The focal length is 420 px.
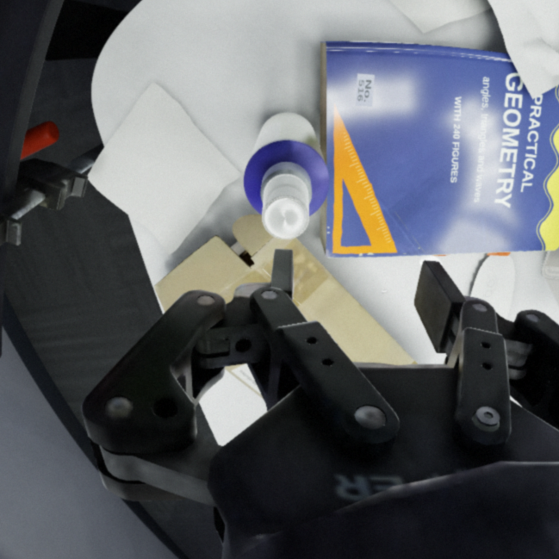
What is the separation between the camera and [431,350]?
475 mm

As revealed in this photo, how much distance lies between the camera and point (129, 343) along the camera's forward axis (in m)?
1.406

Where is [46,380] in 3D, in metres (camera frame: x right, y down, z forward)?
(-0.936, 0.427, 1.494)

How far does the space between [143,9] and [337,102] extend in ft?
0.632

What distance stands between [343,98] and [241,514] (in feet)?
0.992

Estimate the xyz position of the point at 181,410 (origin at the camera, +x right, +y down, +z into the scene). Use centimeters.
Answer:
(-1.9, 2.6, 7.9)

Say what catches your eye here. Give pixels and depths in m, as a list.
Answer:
- blue book (442, 161): 0.320 m
- bottle (295, 137): 0.239 m
- clear cylindrical cap (280, 219): 0.191 m
- crumpled white tissue (558, 37): 0.278 m

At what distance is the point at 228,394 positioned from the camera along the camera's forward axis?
516 mm

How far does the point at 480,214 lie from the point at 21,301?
1510mm

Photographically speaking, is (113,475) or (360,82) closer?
(113,475)

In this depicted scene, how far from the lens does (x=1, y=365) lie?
125.2 cm

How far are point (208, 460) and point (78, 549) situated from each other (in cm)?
191.1

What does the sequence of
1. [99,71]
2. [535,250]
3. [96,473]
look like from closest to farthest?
[99,71]
[535,250]
[96,473]

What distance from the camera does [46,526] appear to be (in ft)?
4.114

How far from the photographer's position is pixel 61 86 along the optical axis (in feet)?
3.199

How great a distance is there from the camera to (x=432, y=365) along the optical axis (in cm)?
10.3

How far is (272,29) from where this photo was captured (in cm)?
31.0

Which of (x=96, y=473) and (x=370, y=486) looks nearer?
(x=370, y=486)
